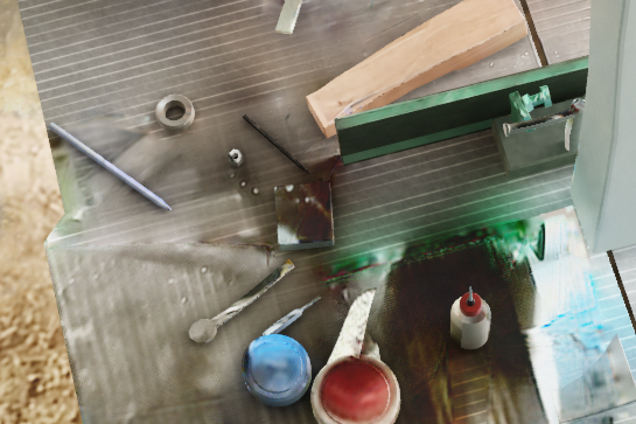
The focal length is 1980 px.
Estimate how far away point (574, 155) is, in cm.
221.5
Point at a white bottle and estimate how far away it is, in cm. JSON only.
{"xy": [480, 326], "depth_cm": 208.9}
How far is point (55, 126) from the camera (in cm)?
227.3
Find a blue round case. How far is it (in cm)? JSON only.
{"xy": [263, 363], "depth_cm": 212.9}
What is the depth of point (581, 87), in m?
2.233
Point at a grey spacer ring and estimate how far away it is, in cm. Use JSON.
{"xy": [183, 122], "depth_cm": 226.4}
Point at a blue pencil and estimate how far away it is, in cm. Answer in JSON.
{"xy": [53, 127], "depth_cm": 227.3}
